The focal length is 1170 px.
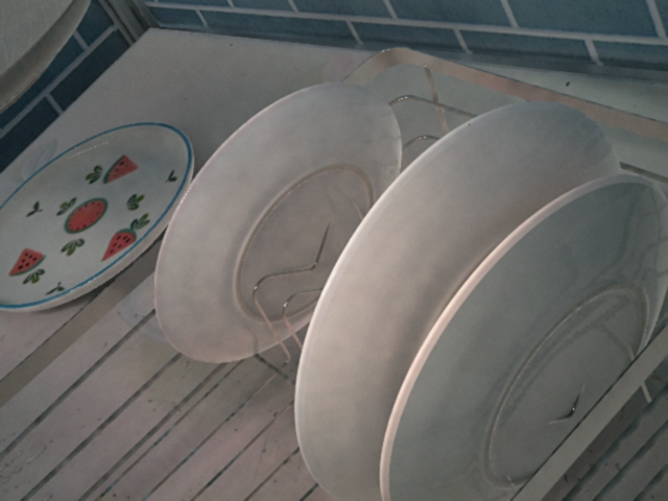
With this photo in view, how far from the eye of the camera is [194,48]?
1.111 metres

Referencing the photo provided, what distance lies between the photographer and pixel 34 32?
0.648m

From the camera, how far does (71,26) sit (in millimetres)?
591

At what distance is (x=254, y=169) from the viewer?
0.594 meters

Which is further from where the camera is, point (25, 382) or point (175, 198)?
point (175, 198)

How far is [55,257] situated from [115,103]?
0.729 feet

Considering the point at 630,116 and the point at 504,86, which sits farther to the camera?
the point at 504,86

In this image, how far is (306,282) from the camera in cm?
67.4

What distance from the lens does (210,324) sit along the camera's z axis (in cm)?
63.7

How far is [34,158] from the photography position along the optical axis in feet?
3.614

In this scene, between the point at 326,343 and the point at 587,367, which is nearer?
the point at 326,343

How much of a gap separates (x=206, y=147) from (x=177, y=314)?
1.206 ft

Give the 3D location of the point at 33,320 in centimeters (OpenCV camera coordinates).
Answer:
(-23.0, 5.4, 90.1)

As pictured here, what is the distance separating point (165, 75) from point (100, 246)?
0.244 metres

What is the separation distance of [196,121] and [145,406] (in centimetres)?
32.2

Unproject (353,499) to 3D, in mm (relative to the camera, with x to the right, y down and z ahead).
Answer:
(8, 109, 516)

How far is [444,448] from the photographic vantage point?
1.496 feet
